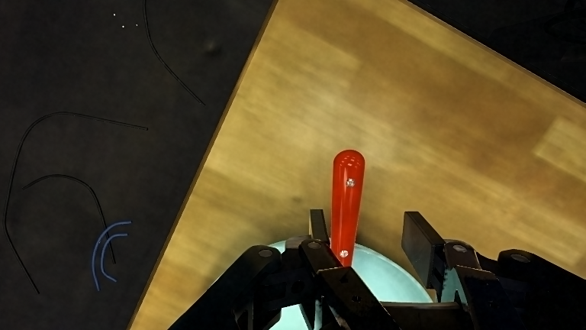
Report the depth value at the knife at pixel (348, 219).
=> about 17.9cm
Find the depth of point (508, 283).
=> about 10.9cm
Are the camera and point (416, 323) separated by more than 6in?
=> no
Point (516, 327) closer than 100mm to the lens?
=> yes
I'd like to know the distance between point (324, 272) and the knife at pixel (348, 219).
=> about 8.7cm
